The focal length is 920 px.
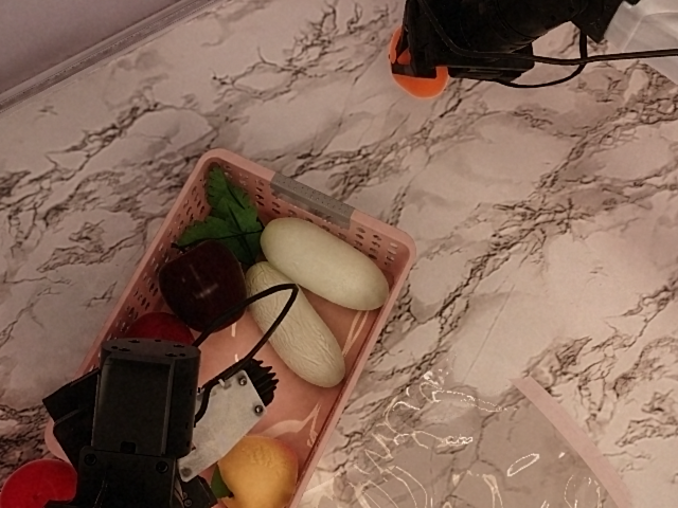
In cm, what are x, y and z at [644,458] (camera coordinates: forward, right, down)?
(84.1, 28.0, 18.8)

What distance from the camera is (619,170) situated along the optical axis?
3.025 ft

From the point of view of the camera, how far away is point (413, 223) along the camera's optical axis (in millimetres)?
894

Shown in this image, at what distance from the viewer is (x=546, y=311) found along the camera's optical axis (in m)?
0.876

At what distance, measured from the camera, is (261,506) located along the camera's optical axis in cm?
75.1

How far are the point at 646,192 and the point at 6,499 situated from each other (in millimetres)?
656

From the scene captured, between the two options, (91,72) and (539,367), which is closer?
(539,367)

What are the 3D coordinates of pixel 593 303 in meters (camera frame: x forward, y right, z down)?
(0.881, 0.244, 0.047)

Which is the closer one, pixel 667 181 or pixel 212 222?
pixel 212 222

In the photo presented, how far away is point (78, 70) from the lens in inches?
37.07

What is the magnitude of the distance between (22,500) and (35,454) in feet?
0.241

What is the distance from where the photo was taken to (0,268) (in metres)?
0.860

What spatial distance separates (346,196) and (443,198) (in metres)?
0.095

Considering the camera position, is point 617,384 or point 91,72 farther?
point 91,72

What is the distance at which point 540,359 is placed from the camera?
33.94 inches

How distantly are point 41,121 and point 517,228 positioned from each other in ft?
1.573

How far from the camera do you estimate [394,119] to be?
925 millimetres
